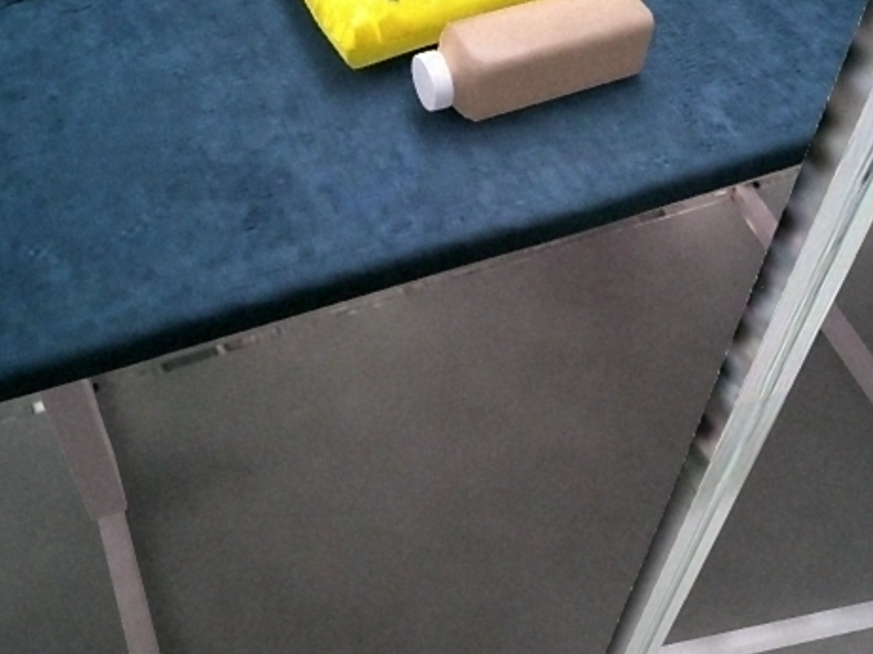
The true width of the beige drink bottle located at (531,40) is 6.7 cm.
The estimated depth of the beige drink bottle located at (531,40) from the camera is 79.2 cm.
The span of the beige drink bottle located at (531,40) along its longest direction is 14.9 cm.
